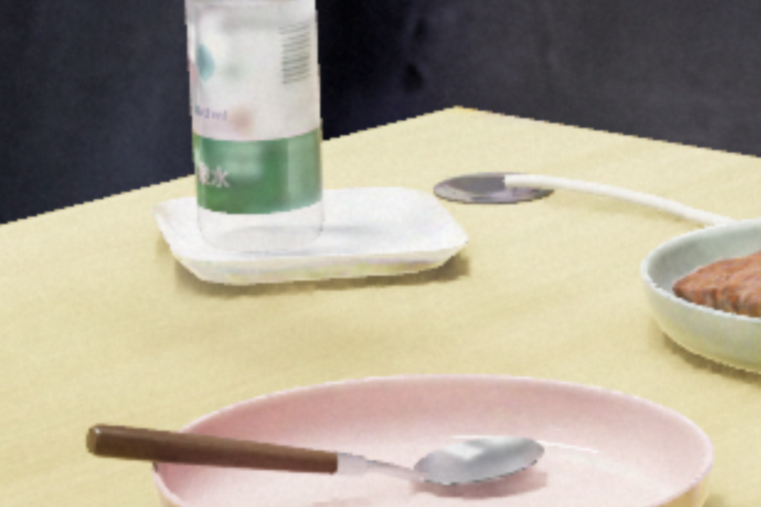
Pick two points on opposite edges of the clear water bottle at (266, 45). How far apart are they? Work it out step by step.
Physical size ≈ 6.3 cm
Opposite edges: (187, 50), (317, 43)
Size in pixels = √((317 - 187)² + (50 - 43)²) = 130 px
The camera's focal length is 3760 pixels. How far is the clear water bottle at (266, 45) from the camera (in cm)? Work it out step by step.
Distance = focal length · physical size / size in pixels = 3760 · 6.3 / 130 = 182.2 cm
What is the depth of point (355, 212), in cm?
189.8
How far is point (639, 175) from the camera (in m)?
1.984
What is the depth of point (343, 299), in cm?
175.5
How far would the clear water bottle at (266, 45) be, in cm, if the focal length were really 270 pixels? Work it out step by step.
Distance = focal length · physical size / size in pixels = 270 · 6.3 / 130 = 13.1 cm
